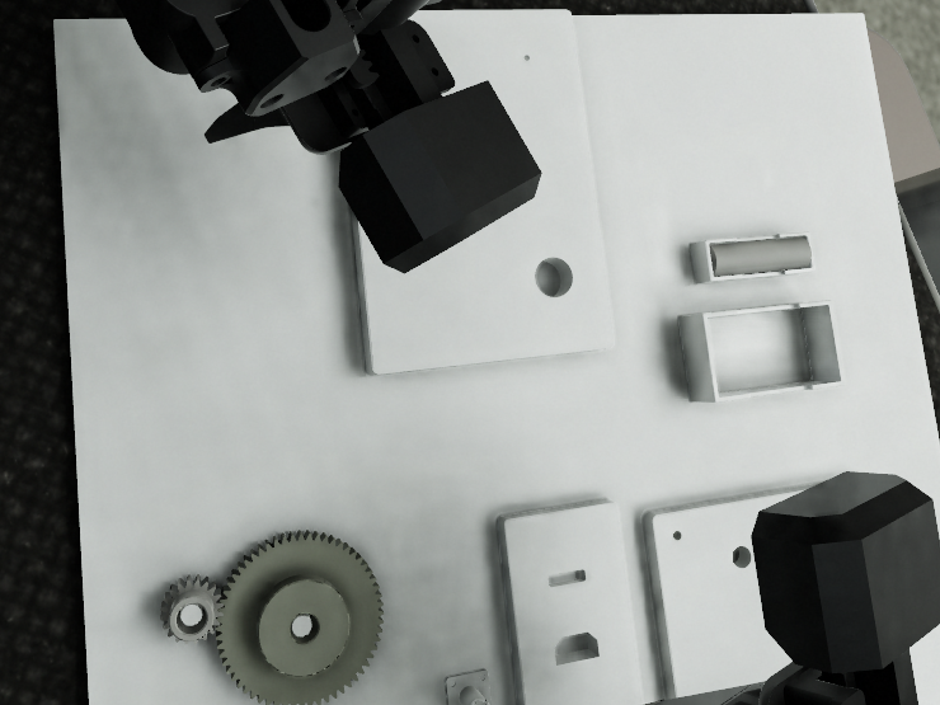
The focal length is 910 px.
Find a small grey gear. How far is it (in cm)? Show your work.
Position in the image: (184, 593)
Opposite edges: (191, 577), (191, 641)
Apparent span = 641 - 577 = 64 px
Physical span ~ 2.4 cm
Depth = focal length * physical span / apparent span = 910 * 2.4 / 64 = 34.1 cm
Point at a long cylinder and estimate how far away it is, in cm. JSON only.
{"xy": [753, 261], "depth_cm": 40.6}
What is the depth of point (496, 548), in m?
0.372
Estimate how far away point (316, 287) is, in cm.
37.0
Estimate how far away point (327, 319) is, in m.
0.369
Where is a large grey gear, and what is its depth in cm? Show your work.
Position in the image: (347, 604)
Opposite edges: (218, 608), (382, 632)
Apparent span = sqrt((382 - 218)**2 + (632 - 608)**2) = 166 px
Physical span ~ 6.2 cm
Depth = focal length * physical span / apparent span = 910 * 6.2 / 166 = 34.0 cm
